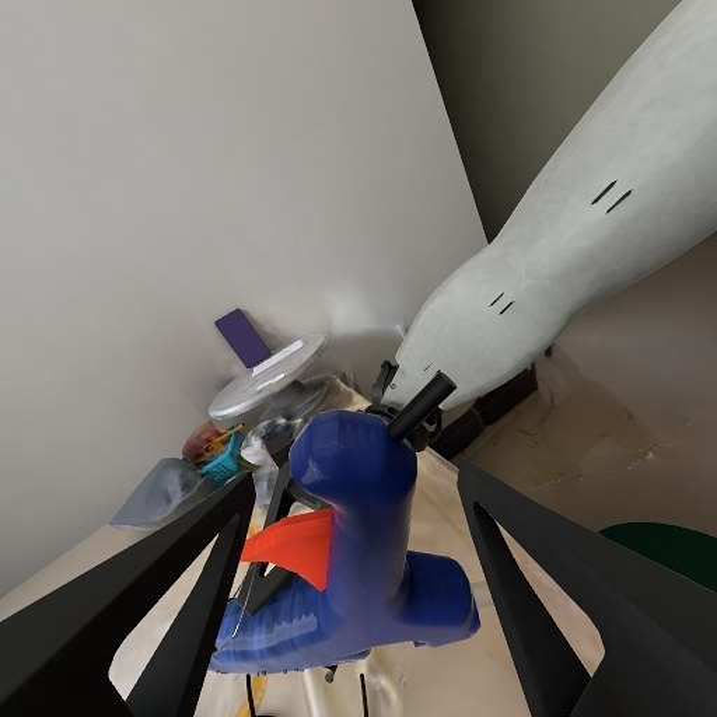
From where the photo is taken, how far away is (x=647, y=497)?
855 millimetres

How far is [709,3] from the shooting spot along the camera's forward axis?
0.391ft

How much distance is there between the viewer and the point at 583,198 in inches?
5.98

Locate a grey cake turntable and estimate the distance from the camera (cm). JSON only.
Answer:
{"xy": [304, 399], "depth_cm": 69.0}

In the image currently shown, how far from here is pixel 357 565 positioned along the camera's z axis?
4.05 inches

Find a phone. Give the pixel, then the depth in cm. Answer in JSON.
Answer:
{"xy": [248, 350], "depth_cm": 80.6}

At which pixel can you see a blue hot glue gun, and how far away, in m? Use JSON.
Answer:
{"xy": [415, 597], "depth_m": 0.129}

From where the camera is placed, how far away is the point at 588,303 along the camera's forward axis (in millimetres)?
178

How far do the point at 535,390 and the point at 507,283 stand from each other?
1483 millimetres

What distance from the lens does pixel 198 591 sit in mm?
82

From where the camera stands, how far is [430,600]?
0.429 feet

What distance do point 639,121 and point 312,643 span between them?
0.31 metres

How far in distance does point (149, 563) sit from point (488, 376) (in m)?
0.21

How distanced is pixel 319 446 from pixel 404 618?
0.350ft

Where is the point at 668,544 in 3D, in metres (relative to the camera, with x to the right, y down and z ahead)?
(0.560, 0.335, 0.485)

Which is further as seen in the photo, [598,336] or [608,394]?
[598,336]

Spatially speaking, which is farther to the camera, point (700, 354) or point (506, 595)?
point (700, 354)

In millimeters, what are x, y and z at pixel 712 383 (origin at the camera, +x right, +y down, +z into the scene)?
(1371, 95, 1041)

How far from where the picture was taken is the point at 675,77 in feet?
0.41

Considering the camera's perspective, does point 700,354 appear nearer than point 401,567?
No
